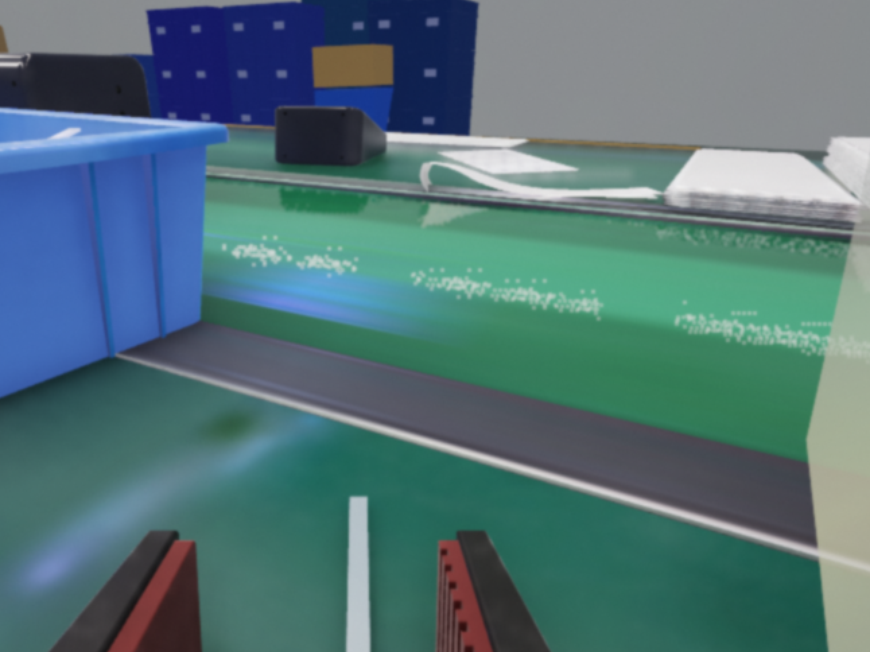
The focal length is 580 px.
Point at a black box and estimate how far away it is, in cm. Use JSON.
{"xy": [337, 144], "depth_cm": 68.7}
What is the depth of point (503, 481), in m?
0.152
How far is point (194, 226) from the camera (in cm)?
23.0
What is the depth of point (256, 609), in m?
0.116
